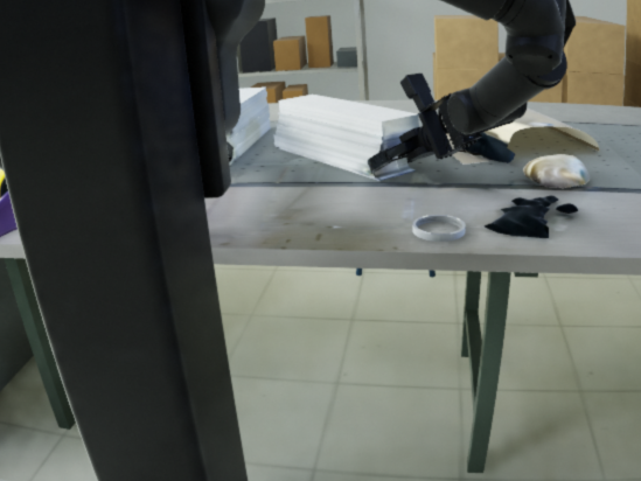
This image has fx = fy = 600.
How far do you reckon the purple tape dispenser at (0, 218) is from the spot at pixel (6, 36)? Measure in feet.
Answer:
2.4 feet
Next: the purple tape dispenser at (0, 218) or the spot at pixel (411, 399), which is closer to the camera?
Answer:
the purple tape dispenser at (0, 218)
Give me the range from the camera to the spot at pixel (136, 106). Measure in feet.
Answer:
1.6 feet
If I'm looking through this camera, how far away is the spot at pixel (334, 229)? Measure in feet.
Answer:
3.3 feet
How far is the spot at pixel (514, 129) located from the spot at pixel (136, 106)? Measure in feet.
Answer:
3.5 feet
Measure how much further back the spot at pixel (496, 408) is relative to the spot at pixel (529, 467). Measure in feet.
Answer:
0.8 feet
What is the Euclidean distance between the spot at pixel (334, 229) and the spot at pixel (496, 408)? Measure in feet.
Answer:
3.4 feet
